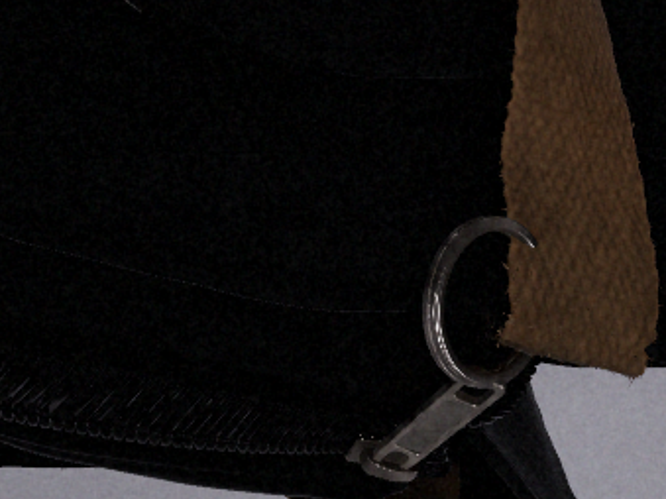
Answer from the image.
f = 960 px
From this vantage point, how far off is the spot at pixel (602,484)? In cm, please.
51.8 centimetres
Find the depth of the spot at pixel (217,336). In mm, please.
132 millimetres
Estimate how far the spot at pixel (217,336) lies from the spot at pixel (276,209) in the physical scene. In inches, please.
0.8 inches
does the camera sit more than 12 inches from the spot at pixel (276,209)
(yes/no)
No
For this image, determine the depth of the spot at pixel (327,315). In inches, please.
5.4 inches
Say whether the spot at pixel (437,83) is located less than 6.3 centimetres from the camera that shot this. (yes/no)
No
